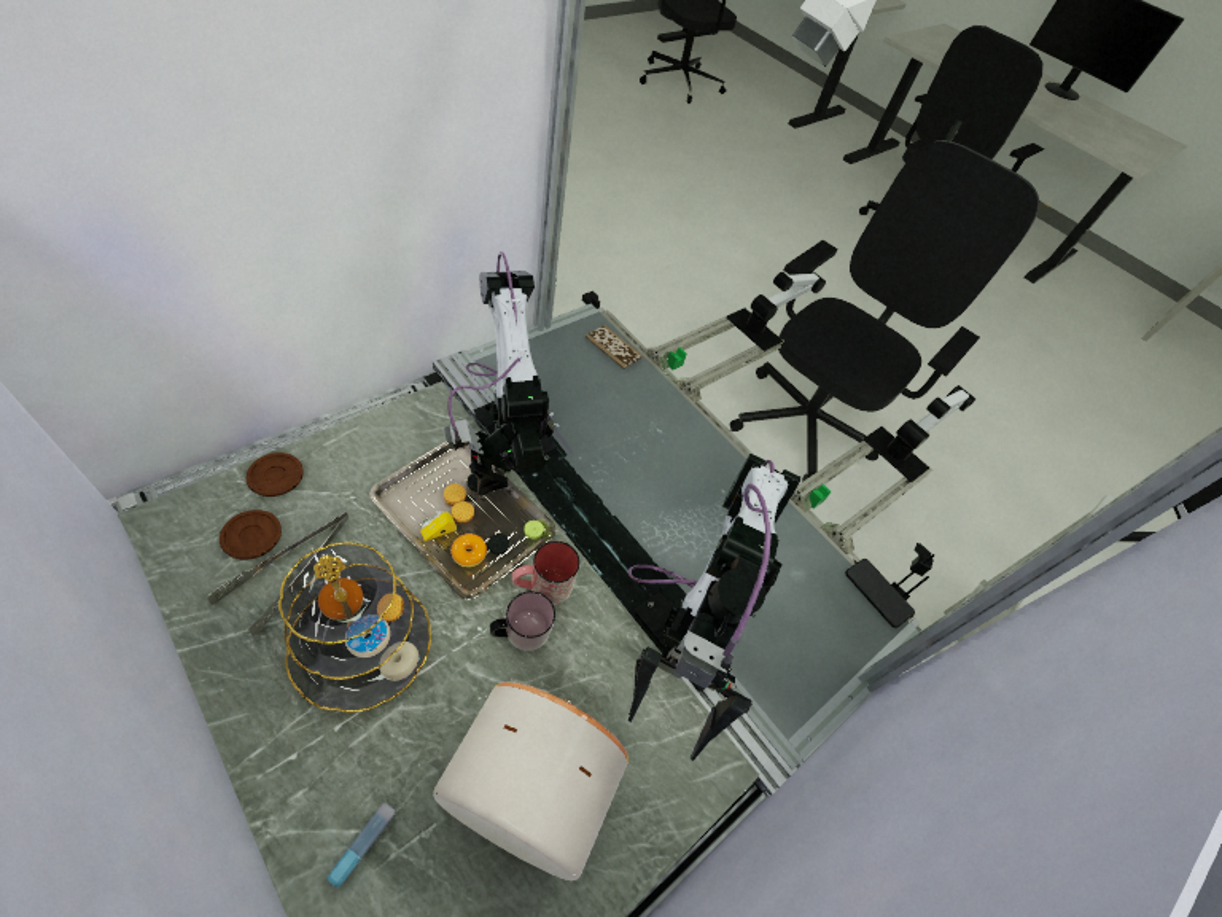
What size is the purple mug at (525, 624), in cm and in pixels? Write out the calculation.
Real size ≈ 10.5 cm
Edge pixels: (510, 641), (548, 599)
Size in pixels = √((548 - 510)² + (641 - 599)²) = 57 px
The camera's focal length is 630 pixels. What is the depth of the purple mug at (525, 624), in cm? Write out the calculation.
Distance from the camera = focal length · real size / size in pixels = 630 · 10.5 / 57 = 116.1 cm
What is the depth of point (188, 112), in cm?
91.5
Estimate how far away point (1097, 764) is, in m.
0.395
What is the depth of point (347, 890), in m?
0.942
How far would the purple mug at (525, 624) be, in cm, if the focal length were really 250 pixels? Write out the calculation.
Distance from the camera = focal length · real size / size in pixels = 250 · 10.5 / 57 = 46.1 cm
